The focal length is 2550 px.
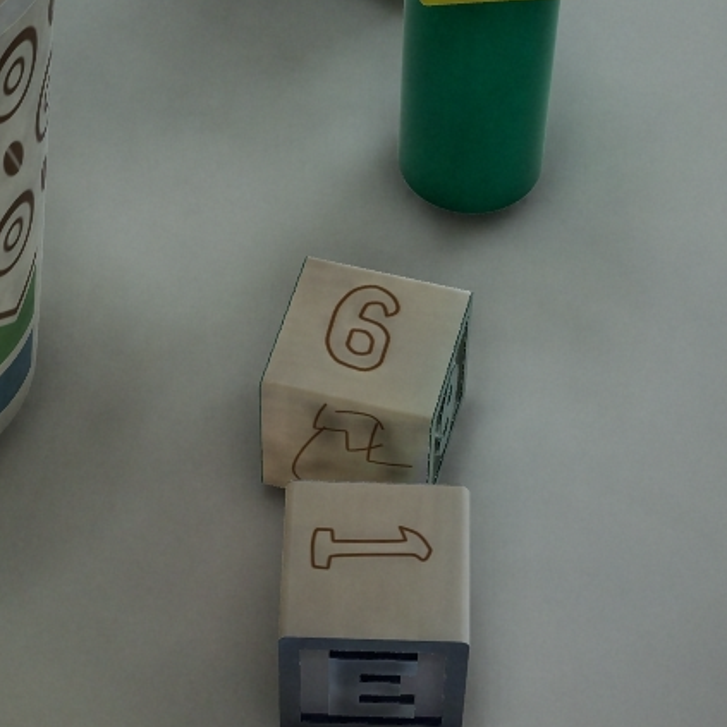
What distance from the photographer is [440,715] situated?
420 millimetres

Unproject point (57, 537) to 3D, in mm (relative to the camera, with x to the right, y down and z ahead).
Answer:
(-53, 30, 445)

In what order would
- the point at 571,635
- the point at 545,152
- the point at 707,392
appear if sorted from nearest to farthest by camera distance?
the point at 571,635, the point at 707,392, the point at 545,152

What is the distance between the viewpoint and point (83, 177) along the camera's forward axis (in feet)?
1.626

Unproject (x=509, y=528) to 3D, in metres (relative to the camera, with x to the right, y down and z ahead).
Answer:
(0.026, 0.029, 0.448)

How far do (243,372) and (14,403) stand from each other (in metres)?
0.042

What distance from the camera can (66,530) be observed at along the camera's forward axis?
0.446 metres

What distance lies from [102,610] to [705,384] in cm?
11.8

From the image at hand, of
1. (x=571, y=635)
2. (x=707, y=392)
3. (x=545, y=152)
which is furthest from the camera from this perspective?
(x=545, y=152)

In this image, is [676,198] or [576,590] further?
[676,198]

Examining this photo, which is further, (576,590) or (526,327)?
(526,327)

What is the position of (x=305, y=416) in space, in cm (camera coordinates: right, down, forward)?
(-1.0, 0.9, 43.2)

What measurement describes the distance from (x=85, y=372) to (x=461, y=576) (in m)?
0.096

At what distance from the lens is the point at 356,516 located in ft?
1.352

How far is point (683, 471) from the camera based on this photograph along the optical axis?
0.456 meters

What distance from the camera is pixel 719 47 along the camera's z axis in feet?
1.706

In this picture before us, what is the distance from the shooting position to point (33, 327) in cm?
44.8

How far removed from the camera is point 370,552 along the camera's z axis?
408mm

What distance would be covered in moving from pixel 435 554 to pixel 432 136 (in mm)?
100

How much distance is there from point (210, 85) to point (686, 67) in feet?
0.316

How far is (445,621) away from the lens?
15.77 inches

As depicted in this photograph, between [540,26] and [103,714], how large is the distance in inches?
5.65

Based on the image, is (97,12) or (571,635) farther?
(97,12)
